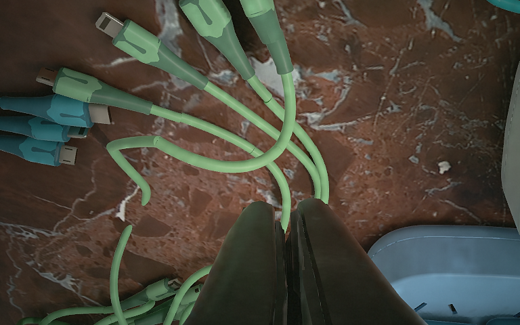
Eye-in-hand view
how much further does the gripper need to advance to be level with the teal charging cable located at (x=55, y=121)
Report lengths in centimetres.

11.9 cm

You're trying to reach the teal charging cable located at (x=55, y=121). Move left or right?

left

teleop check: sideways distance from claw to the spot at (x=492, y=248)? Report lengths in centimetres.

right: 9.1 cm

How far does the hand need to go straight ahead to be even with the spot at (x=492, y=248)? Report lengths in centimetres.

10.8 cm

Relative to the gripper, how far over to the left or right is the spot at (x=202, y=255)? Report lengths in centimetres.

left: 3.1 cm

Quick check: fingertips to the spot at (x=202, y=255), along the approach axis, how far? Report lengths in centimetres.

13.4 cm

